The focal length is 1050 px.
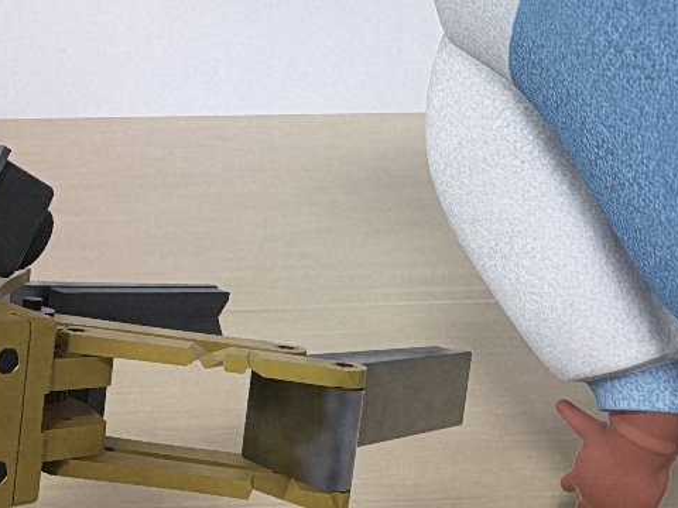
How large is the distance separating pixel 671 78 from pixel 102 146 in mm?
685

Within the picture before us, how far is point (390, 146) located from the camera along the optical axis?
2.974 feet

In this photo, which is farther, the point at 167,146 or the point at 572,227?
the point at 167,146

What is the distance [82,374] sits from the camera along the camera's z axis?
0.225 meters

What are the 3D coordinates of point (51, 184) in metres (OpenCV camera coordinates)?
(-0.224, -0.054, 0.819)

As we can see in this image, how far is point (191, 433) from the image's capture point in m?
0.499

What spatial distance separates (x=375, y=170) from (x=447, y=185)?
452mm

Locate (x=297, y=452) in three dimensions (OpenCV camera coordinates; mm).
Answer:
(-9, 43, 230)

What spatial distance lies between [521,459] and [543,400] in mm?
54

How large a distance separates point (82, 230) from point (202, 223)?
0.083m

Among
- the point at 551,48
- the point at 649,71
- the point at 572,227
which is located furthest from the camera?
the point at 572,227

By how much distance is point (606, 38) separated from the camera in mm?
308

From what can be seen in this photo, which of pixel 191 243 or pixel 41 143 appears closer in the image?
pixel 191 243

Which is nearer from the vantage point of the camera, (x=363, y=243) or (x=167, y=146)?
(x=363, y=243)

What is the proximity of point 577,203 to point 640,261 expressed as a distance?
0.145 ft

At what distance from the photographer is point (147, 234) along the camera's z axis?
725 millimetres

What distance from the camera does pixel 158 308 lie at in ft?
1.141

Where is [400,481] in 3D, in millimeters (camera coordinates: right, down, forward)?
(27, 101, 464)

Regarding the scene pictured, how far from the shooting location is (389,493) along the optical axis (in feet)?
1.498

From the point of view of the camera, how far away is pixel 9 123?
0.970 meters

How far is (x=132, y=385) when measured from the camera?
540 mm

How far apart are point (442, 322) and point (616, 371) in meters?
0.238

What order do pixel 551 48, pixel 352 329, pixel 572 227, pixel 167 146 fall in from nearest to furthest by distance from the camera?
pixel 551 48, pixel 572 227, pixel 352 329, pixel 167 146
